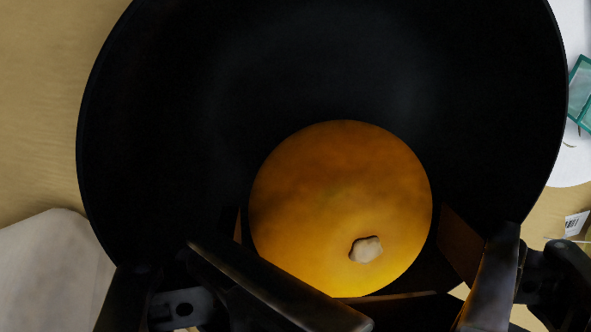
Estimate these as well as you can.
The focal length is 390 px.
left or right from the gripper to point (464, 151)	Right
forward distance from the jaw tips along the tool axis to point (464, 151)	8 millimeters
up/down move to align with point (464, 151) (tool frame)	Up by 27 millimeters
